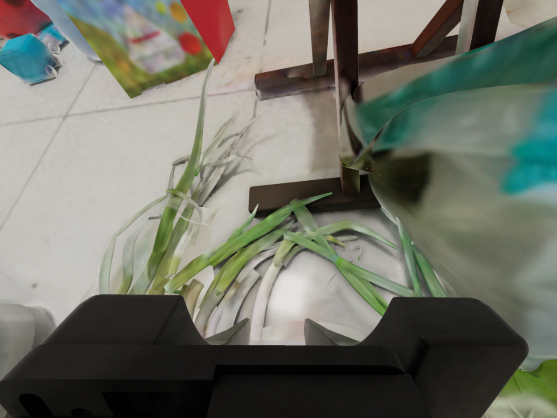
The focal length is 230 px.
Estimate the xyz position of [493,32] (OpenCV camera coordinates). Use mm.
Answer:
(161, -132, 172)

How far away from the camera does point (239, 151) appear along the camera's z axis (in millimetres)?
337

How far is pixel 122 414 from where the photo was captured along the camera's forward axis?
3.8cm

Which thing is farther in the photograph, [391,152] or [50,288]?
[50,288]

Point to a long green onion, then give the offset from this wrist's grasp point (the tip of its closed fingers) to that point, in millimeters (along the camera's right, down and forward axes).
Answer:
(268, 282), offset (-10, 3, 92)

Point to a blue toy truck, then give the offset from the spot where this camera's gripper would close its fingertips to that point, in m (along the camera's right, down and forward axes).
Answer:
[25, 66], offset (-0.554, -0.387, 0.357)

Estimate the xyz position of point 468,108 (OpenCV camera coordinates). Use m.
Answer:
(0.098, -0.052, 0.119)

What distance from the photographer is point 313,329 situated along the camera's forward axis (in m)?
0.120

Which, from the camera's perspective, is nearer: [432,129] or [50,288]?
[432,129]

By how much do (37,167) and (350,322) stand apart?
22.39 inches

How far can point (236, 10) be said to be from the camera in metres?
0.506

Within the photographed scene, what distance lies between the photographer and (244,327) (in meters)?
0.121

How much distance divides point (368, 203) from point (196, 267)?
201 millimetres

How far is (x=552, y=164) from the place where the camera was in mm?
107

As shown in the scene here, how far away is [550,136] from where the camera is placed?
0.343ft

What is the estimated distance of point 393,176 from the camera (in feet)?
0.563

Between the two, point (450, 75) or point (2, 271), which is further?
point (2, 271)

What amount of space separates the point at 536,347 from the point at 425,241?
0.082 metres

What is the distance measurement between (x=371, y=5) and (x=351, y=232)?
1.435 ft
